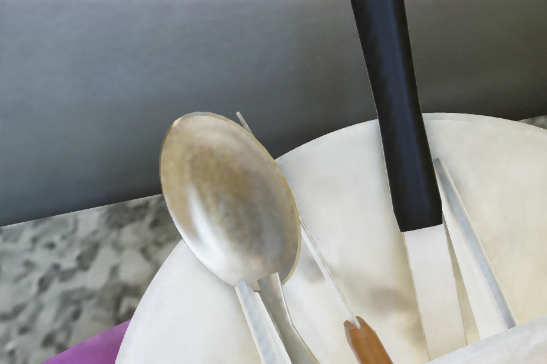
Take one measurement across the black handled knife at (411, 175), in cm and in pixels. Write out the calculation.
True size ≈ 1.5 cm
Edge pixels: (388, 180), (435, 171)
Size in the image = √((435 - 388)² + (180 - 171)²) = 48 px
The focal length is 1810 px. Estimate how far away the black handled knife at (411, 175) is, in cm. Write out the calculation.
Depth = focal length × true size / size in the image = 1810 × 1.5 / 48 = 56.6 cm
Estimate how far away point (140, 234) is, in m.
0.756
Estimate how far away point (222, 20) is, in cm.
71.3
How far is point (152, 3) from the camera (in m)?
0.706
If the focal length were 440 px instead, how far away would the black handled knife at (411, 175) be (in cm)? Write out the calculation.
Depth = focal length × true size / size in the image = 440 × 1.5 / 48 = 13.8 cm
